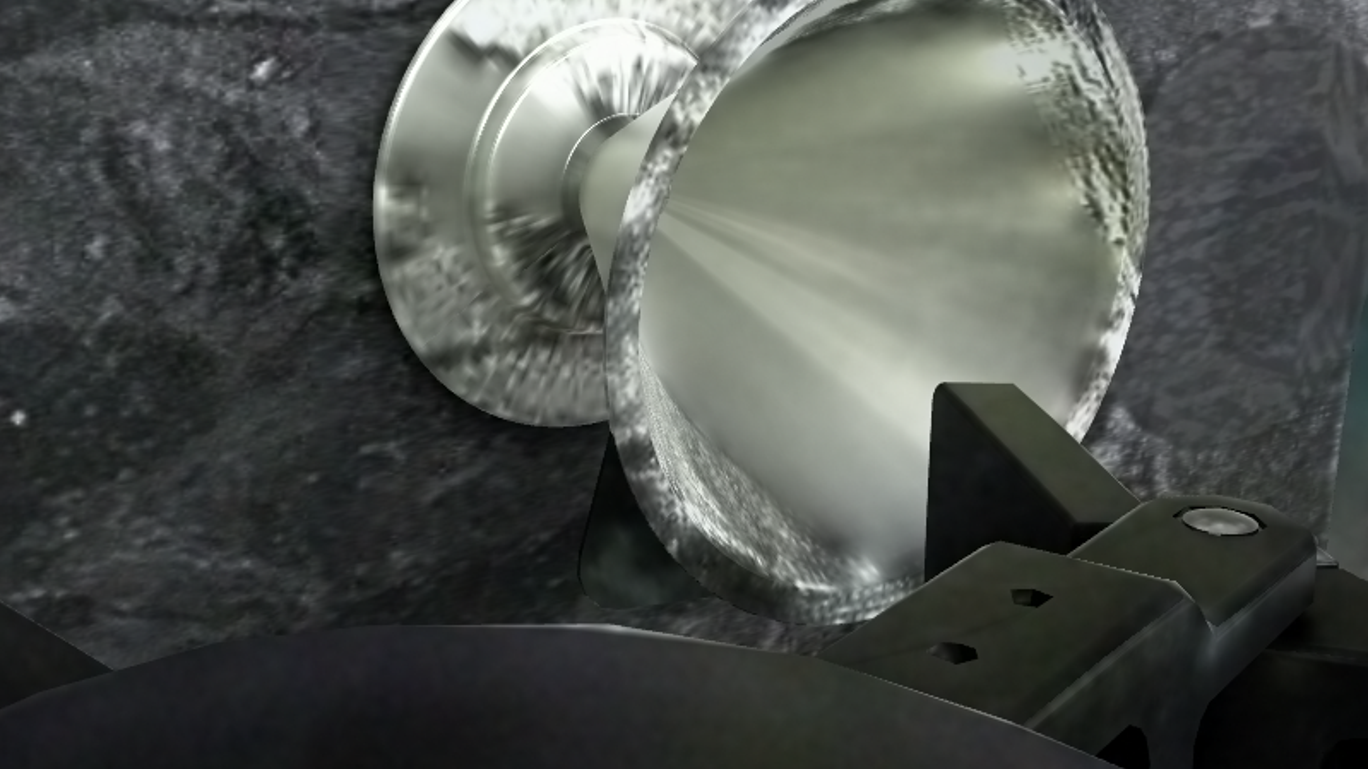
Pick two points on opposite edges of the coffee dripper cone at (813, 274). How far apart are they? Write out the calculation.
Physical size ~ 12.9 cm
Opposite edges: (380, 274), (1141, 274)
Apparent size = 1141 - 380 = 761 px
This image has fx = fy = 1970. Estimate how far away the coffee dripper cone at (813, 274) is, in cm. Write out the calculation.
Distance = focal length * physical size / apparent size = 1970 * 12.9 / 761 = 33.4 cm
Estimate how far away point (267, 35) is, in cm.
33.2
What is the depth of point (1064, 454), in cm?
15.1
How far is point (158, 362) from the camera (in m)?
0.333
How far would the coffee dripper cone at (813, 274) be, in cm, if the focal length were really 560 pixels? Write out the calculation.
Distance = focal length * physical size / apparent size = 560 * 12.9 / 761 = 9.5 cm
